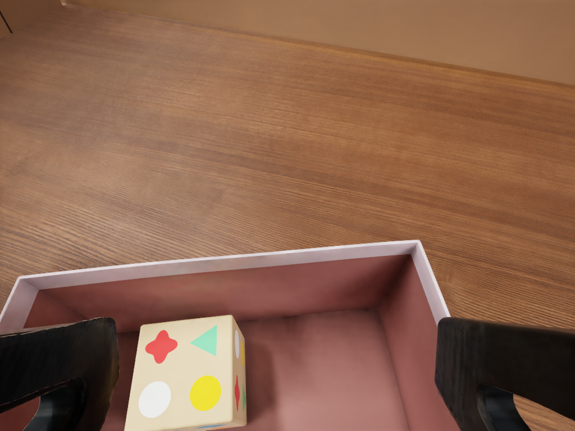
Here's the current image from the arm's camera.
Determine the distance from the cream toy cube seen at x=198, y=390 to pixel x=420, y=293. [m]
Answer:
about 0.116 metres
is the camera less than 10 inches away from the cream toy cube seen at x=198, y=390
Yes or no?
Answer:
yes
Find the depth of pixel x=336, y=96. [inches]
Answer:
about 14.6 inches
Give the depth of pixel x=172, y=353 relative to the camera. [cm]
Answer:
about 16.1 centimetres
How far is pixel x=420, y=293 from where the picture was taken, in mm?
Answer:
about 151 millimetres
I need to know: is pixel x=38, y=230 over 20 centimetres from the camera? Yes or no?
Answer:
yes
